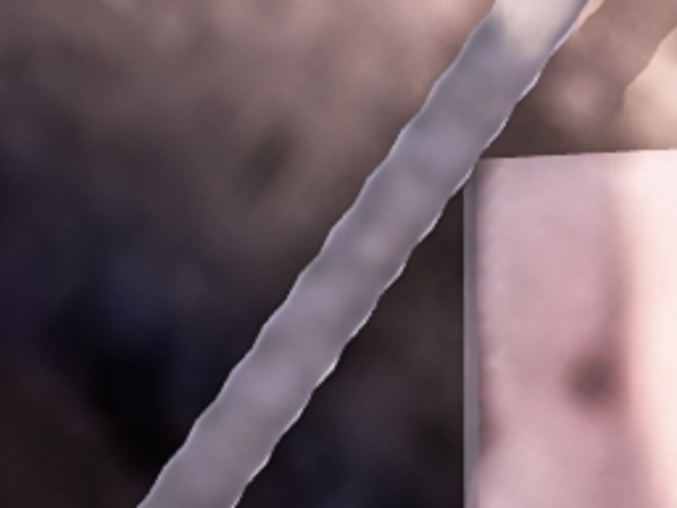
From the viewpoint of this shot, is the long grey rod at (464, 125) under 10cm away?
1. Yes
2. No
2
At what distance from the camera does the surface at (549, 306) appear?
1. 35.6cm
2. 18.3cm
2
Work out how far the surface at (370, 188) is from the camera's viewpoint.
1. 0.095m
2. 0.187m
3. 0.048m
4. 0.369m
2
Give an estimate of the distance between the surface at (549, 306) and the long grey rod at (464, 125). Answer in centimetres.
2.0cm
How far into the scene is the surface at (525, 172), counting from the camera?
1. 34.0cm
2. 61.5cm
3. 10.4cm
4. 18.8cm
4
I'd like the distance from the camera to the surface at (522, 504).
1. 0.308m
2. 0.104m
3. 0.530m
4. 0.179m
4
